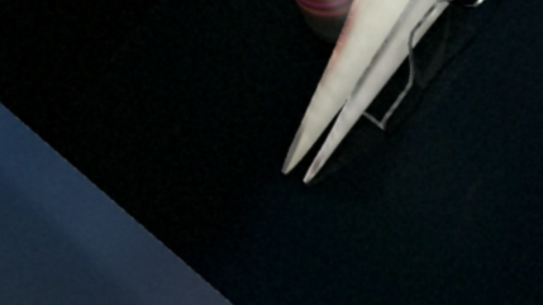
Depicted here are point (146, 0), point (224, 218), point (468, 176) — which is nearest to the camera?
point (468, 176)

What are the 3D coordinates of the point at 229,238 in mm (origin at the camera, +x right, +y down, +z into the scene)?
(-25, 51, 476)

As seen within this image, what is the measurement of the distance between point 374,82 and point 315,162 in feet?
0.187

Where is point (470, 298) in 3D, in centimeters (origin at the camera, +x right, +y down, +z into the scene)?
(10.8, 7.9, 43.5)

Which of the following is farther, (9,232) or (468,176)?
(9,232)

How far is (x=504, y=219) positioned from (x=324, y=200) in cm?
10.1

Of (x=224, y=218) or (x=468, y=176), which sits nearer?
(x=468, y=176)

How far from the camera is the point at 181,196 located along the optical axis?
0.489m

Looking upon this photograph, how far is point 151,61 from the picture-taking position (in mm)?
516

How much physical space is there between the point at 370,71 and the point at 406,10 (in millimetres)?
40

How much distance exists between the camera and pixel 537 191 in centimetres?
44.0

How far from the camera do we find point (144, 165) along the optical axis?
500mm

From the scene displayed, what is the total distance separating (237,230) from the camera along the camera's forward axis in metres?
0.476

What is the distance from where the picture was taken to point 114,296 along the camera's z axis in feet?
1.585

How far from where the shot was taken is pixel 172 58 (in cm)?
51.2

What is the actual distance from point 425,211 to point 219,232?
0.398 ft

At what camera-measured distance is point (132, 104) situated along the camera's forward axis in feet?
1.679

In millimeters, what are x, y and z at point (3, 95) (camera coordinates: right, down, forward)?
(-177, -37, 536)

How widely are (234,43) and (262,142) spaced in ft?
0.218

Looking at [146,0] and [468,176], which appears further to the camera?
[146,0]

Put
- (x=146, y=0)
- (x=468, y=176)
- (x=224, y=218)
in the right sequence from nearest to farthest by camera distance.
(x=468, y=176)
(x=224, y=218)
(x=146, y=0)

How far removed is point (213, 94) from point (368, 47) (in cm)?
10.6

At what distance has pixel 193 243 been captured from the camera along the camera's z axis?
0.481 metres
